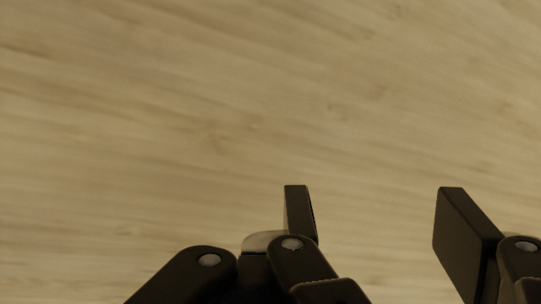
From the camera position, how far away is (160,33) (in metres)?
0.215

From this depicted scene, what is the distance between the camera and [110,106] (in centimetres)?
21.9

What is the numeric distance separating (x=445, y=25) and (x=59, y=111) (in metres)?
0.196

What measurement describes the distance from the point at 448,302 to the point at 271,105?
0.796 ft

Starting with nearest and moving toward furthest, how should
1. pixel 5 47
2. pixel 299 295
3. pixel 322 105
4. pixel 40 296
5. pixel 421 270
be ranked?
1. pixel 299 295
2. pixel 5 47
3. pixel 40 296
4. pixel 322 105
5. pixel 421 270

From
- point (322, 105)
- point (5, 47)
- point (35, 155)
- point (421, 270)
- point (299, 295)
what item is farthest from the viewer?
point (421, 270)

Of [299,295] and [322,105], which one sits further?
[322,105]

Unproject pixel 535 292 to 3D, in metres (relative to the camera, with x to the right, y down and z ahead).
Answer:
(0.047, 0.025, 0.096)

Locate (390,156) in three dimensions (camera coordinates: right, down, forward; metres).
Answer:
(0.068, 0.003, 0.308)

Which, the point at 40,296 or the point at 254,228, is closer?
the point at 40,296

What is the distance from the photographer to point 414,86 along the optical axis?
0.293 metres

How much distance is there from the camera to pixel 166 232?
0.258 meters

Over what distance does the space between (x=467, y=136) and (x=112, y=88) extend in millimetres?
218

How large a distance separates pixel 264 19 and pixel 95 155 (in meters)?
0.092

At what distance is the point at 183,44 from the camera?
222mm

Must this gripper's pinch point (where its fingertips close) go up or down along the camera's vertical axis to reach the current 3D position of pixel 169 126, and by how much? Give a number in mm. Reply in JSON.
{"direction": "up", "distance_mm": 30}

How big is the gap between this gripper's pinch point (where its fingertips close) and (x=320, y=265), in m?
0.061

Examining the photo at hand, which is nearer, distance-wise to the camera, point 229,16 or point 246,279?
point 246,279

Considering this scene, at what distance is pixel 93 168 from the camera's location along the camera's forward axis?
8.92 inches

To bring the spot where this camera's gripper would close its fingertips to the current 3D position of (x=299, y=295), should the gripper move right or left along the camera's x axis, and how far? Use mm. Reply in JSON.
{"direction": "left", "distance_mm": 26}

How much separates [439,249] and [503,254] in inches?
1.70

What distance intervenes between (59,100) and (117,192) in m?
0.049

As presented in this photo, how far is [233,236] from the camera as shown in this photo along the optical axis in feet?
0.915

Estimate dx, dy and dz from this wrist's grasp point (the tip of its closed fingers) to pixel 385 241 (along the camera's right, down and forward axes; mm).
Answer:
(40, 37, 169)

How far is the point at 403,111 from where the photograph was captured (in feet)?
0.975

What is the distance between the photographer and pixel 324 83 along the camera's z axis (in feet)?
0.865

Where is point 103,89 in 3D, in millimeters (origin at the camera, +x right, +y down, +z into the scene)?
(-66, -25, 214)
